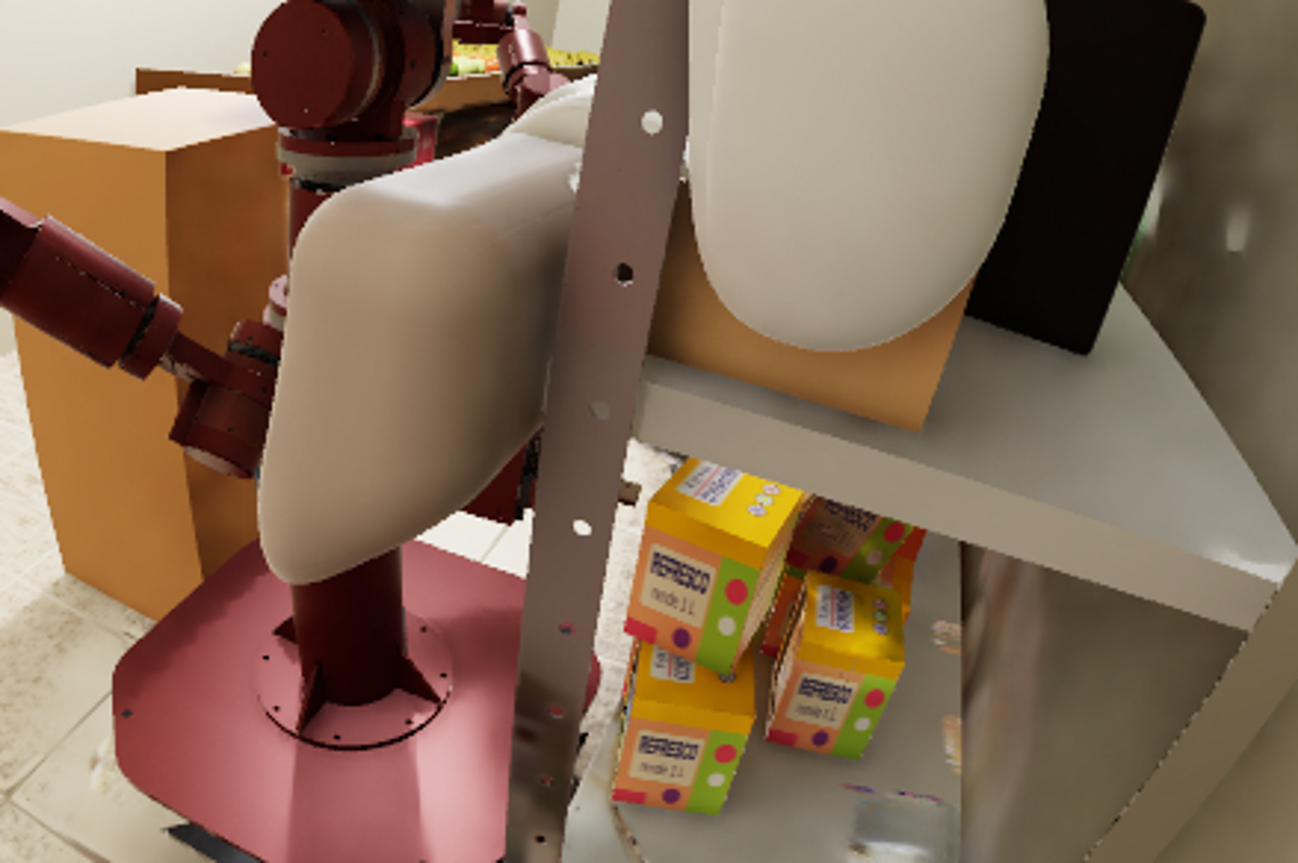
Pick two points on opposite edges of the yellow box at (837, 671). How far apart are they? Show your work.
True size ≈ 14.7 cm
Opposite edges: (817, 752), (860, 582)
Apparent size = √((860 − 817)² + (752 − 582)²) = 175 px
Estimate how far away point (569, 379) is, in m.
0.294
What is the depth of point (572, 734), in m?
0.379
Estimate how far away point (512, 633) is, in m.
1.114
